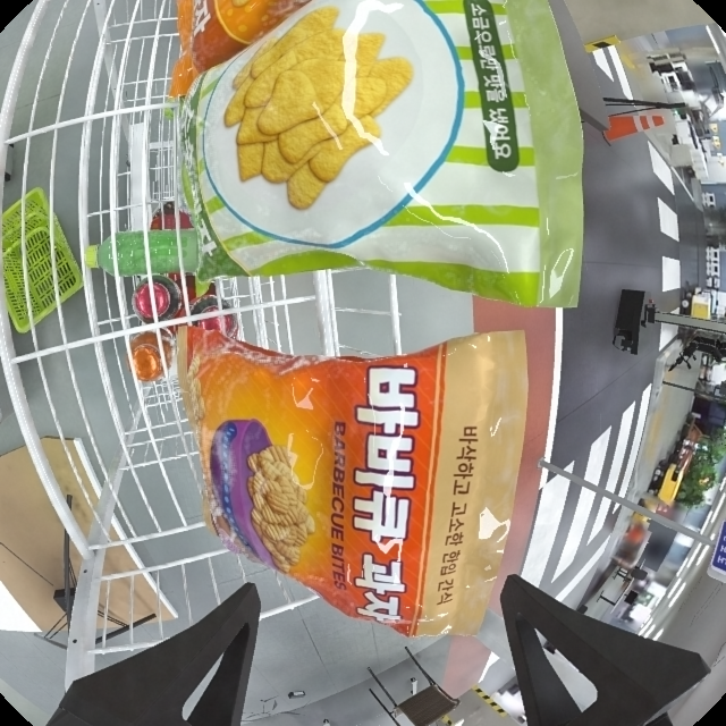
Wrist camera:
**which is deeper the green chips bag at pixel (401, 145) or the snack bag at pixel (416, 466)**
The snack bag

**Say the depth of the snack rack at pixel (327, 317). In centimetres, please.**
25.0 centimetres

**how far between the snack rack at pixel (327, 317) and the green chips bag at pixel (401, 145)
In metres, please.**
0.165 metres

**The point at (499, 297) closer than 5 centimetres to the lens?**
No

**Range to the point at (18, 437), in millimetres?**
723 millimetres

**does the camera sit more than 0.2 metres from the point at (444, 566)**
No

